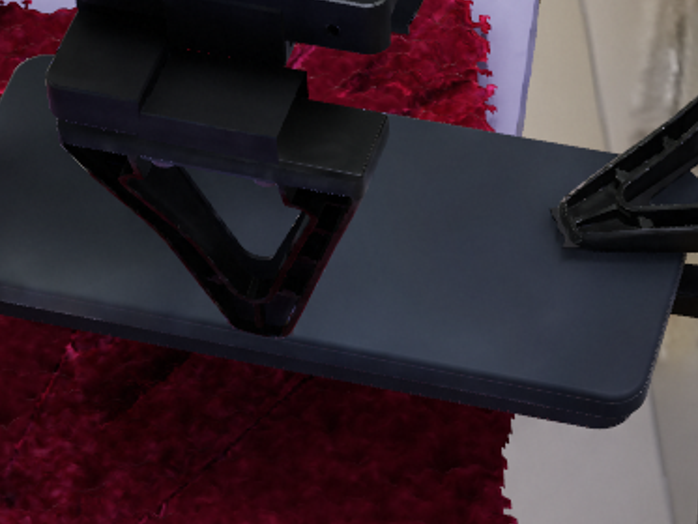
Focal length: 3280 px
Question: Tell me the distance from the camera to the dark grey rounded slab at pixel (208, 350). [centimetres] Number only.
Answer: 72.6

Question: Of the point at (262, 253) and the point at (152, 116), which has the smaller depth?
Answer: point at (152, 116)

Question: Of the point at (23, 210) and the point at (105, 29), which has the smaller depth?
Answer: point at (105, 29)

Question: If I'm looking through this camera, how far away is the point at (223, 508)? [centimetres] Number only.
Answer: 76.2

Question: I want to know how far the dark grey rounded slab at pixel (208, 350) is from the point at (223, 508). [centimetres] Number only.
Answer: 5.2

Question: I'd like the distance from the camera to the point at (2, 55). [centimetres] Number only.
Answer: 86.5

Question: Can you tell how far the point at (21, 328) is from the camera? [centimetres] Number only.
Answer: 80.0

Question: Find the distance between the point at (2, 55) and the point at (105, 29). [centimetres] Number only.
Answer: 23.4

